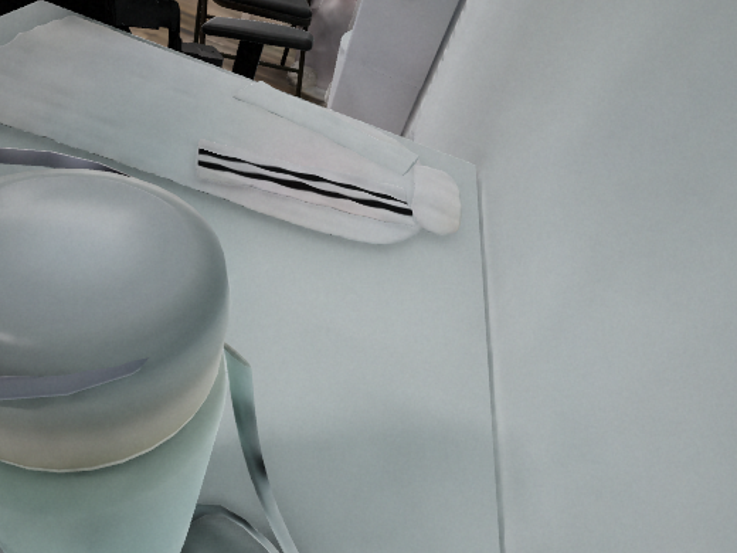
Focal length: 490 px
For this photo, is the white cloth at pixel (x=350, y=168) or the spot at pixel (x=641, y=160) closer to the camera?
Answer:
the spot at pixel (x=641, y=160)
Say whether the spot at pixel (x=732, y=4) is located less than 54 cm from the camera that shot this.
Answer:
yes
Tell me the distance from the camera to the spot at pixel (x=89, y=99).
Answer:
about 48.0 cm
